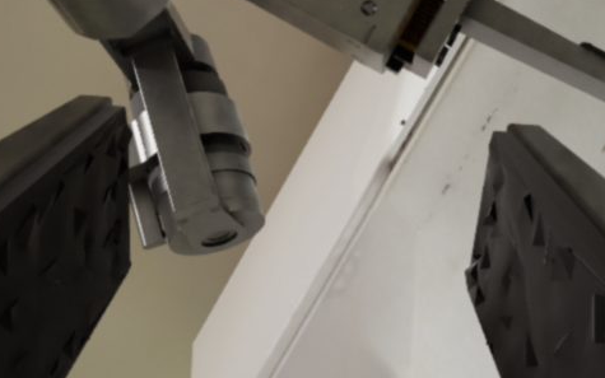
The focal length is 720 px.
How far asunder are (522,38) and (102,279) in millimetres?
173

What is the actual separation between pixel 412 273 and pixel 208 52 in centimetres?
80.8

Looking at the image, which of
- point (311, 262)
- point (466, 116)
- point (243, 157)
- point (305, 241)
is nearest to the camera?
point (243, 157)

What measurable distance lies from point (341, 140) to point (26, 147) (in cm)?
146.6

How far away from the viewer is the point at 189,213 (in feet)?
1.399

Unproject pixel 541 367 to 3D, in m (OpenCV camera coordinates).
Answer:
(0.021, 0.015, 0.062)

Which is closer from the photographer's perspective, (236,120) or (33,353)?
(33,353)

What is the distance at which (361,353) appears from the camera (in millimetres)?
1259

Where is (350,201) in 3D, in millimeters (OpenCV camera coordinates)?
(84, 22, 1250)

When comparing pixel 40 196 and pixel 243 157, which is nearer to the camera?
pixel 40 196

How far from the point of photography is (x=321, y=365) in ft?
4.117

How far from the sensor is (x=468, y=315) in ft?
4.168

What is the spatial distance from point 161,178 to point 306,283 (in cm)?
81.5

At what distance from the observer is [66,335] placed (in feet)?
0.233

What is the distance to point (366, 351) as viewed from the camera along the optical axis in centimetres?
126.0

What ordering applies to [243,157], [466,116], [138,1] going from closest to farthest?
[138,1] < [243,157] < [466,116]

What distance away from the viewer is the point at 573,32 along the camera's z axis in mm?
1194

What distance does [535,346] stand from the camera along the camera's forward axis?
0.065 meters

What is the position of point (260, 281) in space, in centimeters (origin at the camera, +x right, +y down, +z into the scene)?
(-9.1, 20.2, 156.7)

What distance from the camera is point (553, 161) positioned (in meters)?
0.073

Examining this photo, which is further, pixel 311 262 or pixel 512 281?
pixel 311 262
